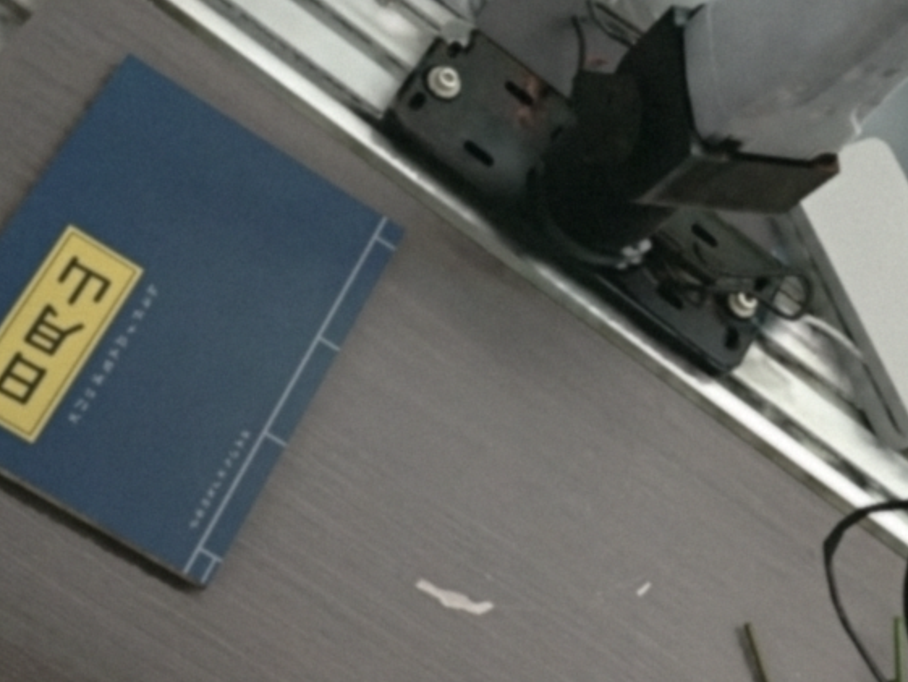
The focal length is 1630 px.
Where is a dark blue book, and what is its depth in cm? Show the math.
Location: (146, 426)
Endpoints: (5, 229), (309, 404)
Span in the image = √((309 - 5)² + (404 - 229)²) = 351 px
Actual span ≈ 13.8 cm
Distance from the camera = focal length × actual span / span in the image = 1630 × 13.8 / 351 = 64.1 cm
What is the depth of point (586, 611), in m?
0.71
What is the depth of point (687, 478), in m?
0.75
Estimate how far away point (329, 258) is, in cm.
69.6
